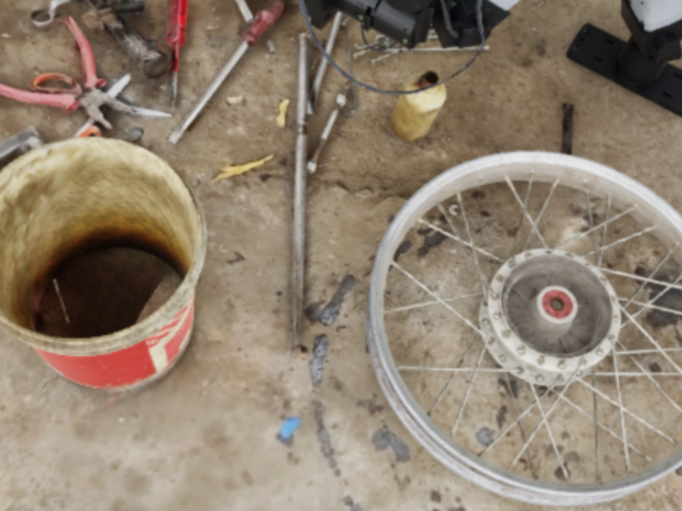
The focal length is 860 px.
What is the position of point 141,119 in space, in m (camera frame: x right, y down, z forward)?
(-0.268, -0.183, 1.152)

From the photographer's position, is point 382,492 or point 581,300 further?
point 581,300

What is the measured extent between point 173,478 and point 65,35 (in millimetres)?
642

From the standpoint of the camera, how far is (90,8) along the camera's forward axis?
116.7cm

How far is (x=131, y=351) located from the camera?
0.840m

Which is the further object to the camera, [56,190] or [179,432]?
[179,432]

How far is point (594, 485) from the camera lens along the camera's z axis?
88.2 cm

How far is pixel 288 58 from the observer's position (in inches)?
47.83

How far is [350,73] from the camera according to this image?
1211 millimetres

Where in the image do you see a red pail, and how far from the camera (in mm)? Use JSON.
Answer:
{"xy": [79, 206], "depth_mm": 942}

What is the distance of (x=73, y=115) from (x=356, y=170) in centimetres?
38.5

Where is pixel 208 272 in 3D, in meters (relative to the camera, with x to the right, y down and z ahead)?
(-0.161, 0.020, 1.040)

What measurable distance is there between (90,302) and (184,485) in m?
0.242

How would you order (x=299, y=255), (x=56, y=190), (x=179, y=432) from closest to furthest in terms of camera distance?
(x=56, y=190)
(x=179, y=432)
(x=299, y=255)

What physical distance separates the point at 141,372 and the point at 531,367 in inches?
17.18

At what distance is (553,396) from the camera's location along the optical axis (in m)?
1.006

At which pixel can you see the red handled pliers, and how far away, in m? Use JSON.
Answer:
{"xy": [93, 105], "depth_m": 1.132}

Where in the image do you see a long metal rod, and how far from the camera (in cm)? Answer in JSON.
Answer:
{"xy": [302, 64], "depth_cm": 118.6}

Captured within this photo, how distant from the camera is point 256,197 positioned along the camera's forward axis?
1.101 meters

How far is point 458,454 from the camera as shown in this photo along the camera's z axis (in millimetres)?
884
